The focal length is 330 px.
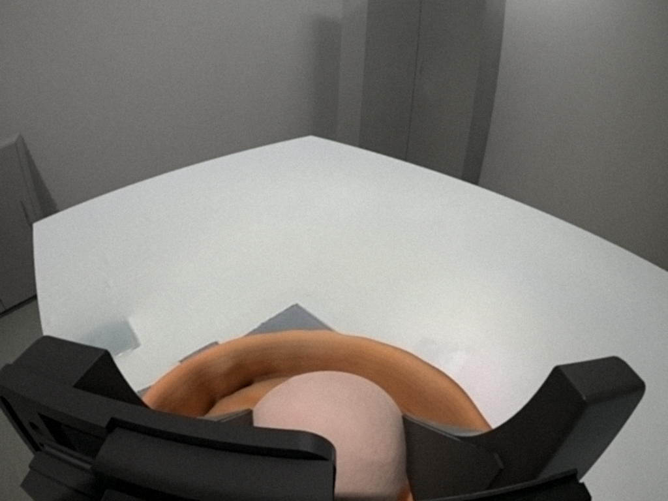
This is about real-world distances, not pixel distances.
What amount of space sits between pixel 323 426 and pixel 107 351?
0.09 m

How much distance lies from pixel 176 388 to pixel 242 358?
0.05 metres

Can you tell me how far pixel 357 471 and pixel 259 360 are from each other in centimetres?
13.6

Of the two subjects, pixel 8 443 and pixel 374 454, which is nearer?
pixel 374 454

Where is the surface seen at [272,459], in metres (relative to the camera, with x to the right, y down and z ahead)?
(-0.007, 0.024, 0.033)

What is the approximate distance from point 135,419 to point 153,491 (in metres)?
0.01

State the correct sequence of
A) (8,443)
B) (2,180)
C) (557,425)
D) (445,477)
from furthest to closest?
(2,180), (8,443), (445,477), (557,425)

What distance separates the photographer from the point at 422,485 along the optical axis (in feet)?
0.33

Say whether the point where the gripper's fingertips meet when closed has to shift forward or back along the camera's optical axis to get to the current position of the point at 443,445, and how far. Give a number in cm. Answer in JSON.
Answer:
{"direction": "back", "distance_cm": 5.6}

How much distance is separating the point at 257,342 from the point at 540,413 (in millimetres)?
200

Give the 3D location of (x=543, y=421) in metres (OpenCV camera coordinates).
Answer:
(0.039, 0.032, 0.048)

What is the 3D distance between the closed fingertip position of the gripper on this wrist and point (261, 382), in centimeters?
11.4

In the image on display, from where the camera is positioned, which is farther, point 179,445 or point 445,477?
point 445,477

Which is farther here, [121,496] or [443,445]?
[443,445]

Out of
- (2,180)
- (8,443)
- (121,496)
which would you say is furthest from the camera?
(2,180)

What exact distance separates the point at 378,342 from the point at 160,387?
150 mm

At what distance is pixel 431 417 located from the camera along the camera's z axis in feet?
0.68

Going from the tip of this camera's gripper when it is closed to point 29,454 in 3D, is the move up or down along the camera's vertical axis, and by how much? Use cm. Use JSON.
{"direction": "down", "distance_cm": 64.6}

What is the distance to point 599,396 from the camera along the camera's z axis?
0.04 metres

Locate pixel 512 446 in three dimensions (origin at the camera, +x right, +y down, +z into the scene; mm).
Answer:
(38, 42, 56)

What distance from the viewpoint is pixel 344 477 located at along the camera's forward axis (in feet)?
0.34

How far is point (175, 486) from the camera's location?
2.7cm

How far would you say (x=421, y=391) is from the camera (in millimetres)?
207

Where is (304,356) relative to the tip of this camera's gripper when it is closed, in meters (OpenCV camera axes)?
(-0.017, -0.004, 0.089)

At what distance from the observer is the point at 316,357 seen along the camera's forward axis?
0.23m

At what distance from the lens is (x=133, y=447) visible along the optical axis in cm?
3.1

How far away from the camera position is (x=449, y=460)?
0.08 meters
